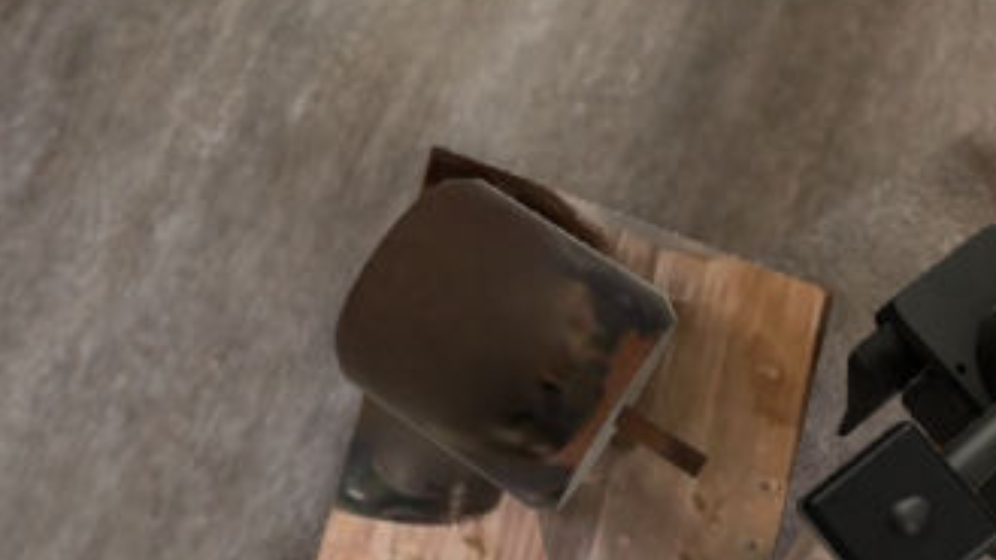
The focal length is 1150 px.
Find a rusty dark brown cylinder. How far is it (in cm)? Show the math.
Position in the image: (537, 352)
Endpoints: (372, 251), (698, 468)
Apparent span = √((698 − 372)² + (468 − 251)²) = 392 px
True span ≈ 15.0 cm
Depth = focal length × true span ÷ apparent span = 1150 × 15.0 ÷ 392 = 44.0 cm
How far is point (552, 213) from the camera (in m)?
0.53
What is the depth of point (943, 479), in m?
0.33
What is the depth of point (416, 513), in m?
0.50
